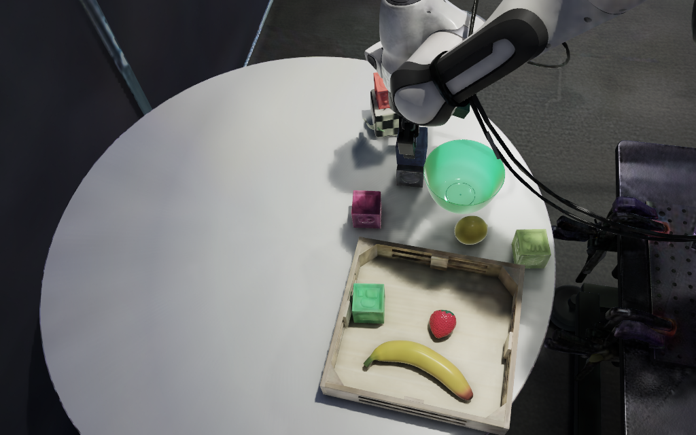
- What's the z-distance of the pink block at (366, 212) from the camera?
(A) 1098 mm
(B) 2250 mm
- A
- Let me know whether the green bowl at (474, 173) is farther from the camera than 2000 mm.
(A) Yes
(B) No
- B
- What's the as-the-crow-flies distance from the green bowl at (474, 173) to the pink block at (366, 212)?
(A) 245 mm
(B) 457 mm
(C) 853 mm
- A
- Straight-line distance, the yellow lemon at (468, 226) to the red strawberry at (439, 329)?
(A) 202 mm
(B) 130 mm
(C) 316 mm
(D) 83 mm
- A
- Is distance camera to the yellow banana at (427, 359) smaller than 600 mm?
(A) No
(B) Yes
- A
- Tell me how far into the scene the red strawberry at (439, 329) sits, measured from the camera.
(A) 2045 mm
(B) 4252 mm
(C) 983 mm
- C
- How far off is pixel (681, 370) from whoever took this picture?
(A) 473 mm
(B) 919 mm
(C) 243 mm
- B
